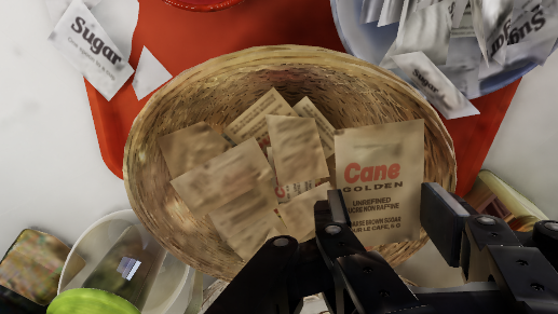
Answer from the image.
Q1. Along whichever side is longest, how long is the brown sachet near x=199, y=190? Reply in plain English.
A1. Along its longest axis, the brown sachet near x=199, y=190 measures 7.7 centimeters.

Q2. Teleop here, how wide is the brown sachet near x=199, y=190 so I can set the jaws? Reply in plain English.
A2. The breadth of the brown sachet near x=199, y=190 is about 3.9 centimeters.

Q3. How far is the brown paper packet near x=397, y=164 from the brown sachet near x=199, y=190? Reply in plain English.
A3. The brown sachet near x=199, y=190 lies at a distance from the brown paper packet near x=397, y=164 of about 16.6 centimeters.

